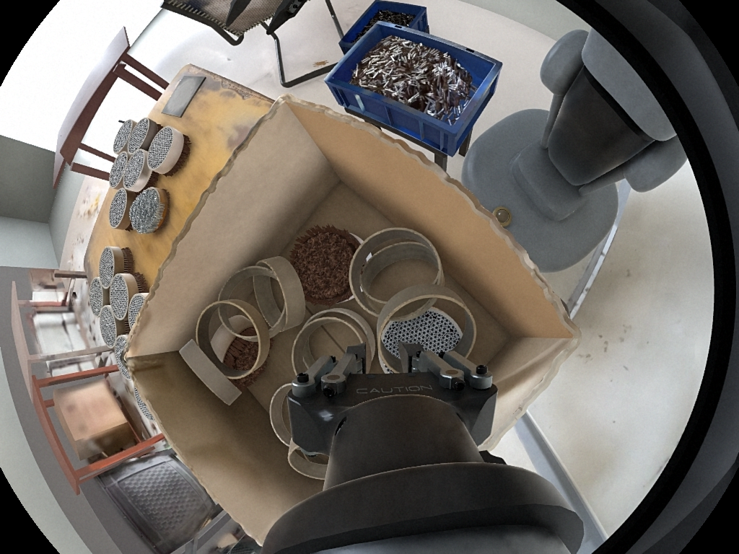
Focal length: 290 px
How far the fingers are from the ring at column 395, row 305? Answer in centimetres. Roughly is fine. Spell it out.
Three centimetres.
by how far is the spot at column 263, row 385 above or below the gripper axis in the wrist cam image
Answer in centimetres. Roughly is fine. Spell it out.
Down by eleven centimetres.
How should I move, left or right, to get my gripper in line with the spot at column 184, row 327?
Left.
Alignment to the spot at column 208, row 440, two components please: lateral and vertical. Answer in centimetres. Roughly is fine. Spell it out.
Left by twenty centimetres; down by fourteen centimetres.
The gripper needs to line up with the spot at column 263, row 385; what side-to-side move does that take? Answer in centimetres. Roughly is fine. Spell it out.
Left by seventeen centimetres.
